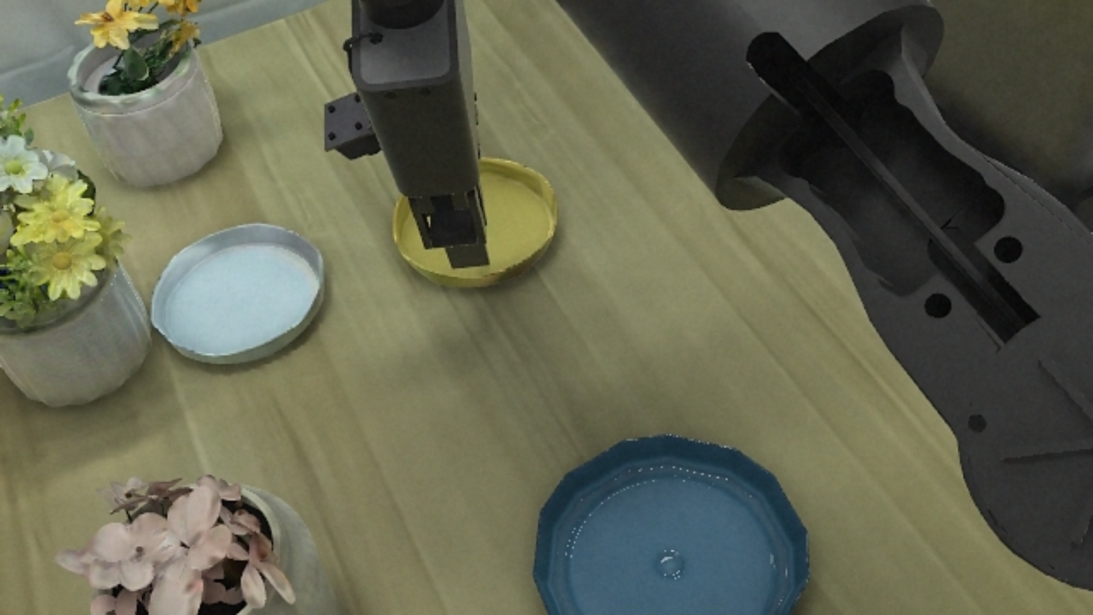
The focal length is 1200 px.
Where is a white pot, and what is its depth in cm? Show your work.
Position in the image: (134, 72)
Edges: (71, 103), (208, 81)
Span in pixels = √((208 − 71)² + (103 − 81)²) = 139 px
Physical span ≈ 9.0 cm
Depth = focal length × physical span / span in pixels = 1200 × 9.0 / 139 = 77.7 cm
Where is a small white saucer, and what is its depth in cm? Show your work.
Position in the image: (263, 308)
Edges: (152, 293), (322, 293)
Span in pixels = 322 − 152 = 170 px
Physical span ≈ 11.3 cm
Depth = focal length × physical span / span in pixels = 1200 × 11.3 / 170 = 79.8 cm
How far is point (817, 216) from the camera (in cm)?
29.1
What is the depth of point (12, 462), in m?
0.702
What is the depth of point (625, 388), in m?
0.697
